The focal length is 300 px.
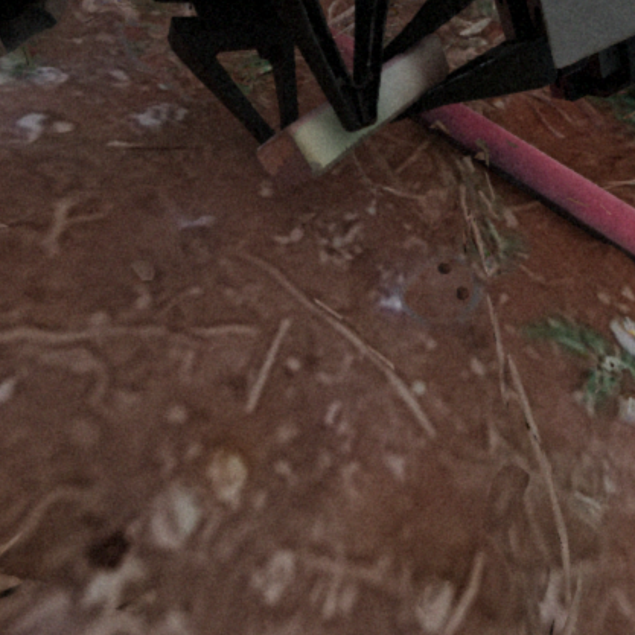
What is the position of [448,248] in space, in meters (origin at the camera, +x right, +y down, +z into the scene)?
(0.083, -0.048, 0.176)

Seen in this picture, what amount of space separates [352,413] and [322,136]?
0.13 meters

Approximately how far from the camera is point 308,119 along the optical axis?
0.10 meters

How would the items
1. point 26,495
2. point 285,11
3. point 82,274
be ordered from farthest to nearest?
point 82,274, point 26,495, point 285,11

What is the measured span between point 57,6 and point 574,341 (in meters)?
0.27

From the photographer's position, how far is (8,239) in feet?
0.48

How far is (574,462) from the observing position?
0.15 meters

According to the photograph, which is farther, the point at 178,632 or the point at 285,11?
the point at 178,632

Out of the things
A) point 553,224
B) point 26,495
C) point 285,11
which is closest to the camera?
point 285,11

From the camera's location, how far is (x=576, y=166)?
0.21 m

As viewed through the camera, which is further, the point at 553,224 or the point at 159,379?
the point at 553,224

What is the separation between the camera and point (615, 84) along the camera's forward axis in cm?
9.8

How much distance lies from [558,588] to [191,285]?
0.699 ft

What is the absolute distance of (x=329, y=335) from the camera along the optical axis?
161mm

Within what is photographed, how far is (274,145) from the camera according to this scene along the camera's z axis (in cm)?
11.5

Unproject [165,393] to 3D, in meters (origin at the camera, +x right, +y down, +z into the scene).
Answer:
(-0.066, 0.028, 0.145)

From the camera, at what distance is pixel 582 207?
179 millimetres

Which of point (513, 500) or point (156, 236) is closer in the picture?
point (513, 500)

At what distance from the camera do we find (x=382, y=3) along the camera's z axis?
8.1 centimetres

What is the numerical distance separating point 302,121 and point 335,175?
0.09 metres

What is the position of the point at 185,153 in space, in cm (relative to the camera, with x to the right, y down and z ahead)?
(-8.7, -11.2, 17.9)

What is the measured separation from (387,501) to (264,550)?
0.05m

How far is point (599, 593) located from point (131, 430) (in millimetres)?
210
